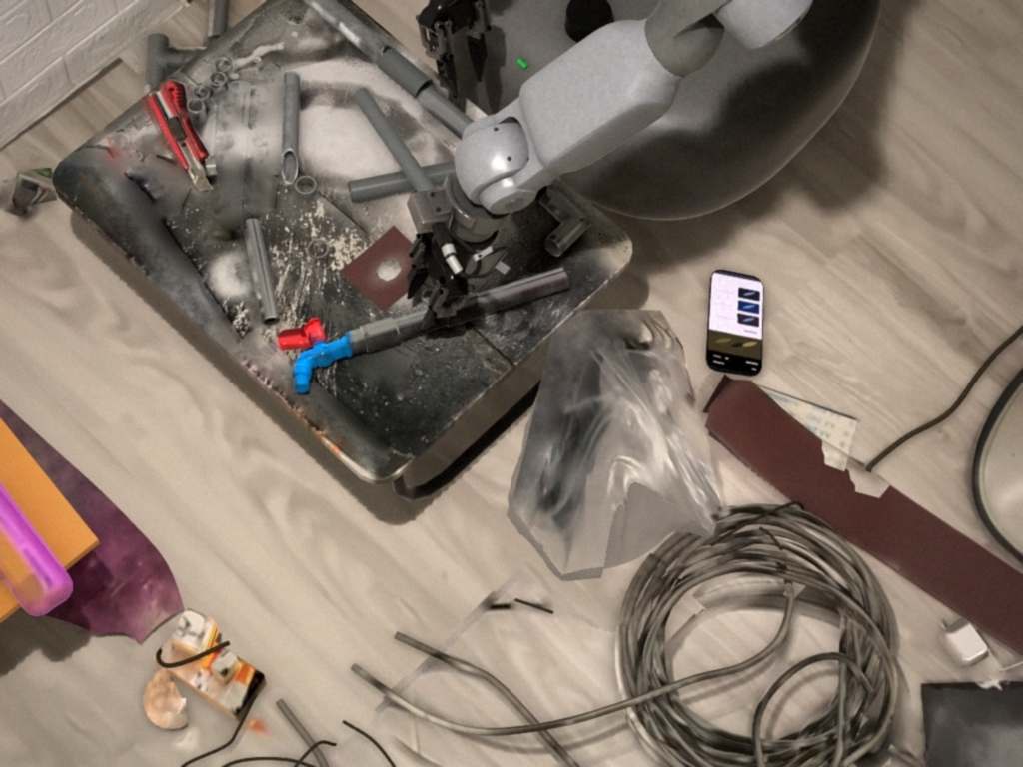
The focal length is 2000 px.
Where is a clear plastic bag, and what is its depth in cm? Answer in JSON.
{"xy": [607, 473], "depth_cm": 246.4}
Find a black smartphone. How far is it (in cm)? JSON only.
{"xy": [735, 355], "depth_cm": 271.1}
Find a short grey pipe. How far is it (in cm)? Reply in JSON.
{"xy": [411, 77], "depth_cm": 253.8}
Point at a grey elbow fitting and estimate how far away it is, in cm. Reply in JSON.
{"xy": [573, 223], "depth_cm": 246.3}
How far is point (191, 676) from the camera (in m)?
2.459
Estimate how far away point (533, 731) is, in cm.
245.0
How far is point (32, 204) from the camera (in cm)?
277.5
